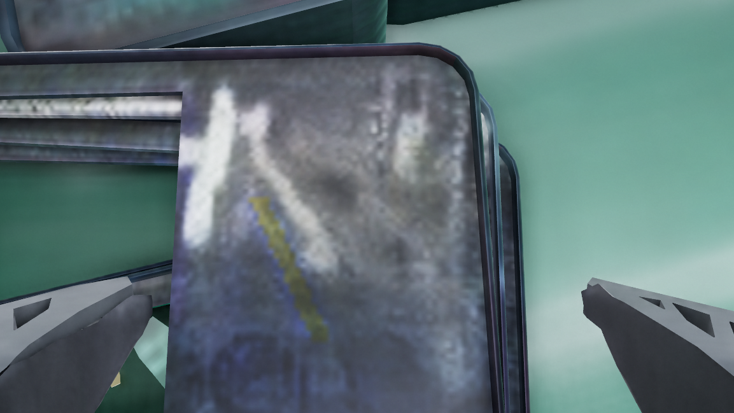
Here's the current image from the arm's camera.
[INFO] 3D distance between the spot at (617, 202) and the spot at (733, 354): 97 millimetres
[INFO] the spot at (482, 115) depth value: 143 millimetres
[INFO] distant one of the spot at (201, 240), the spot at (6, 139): The spot at (6, 139)
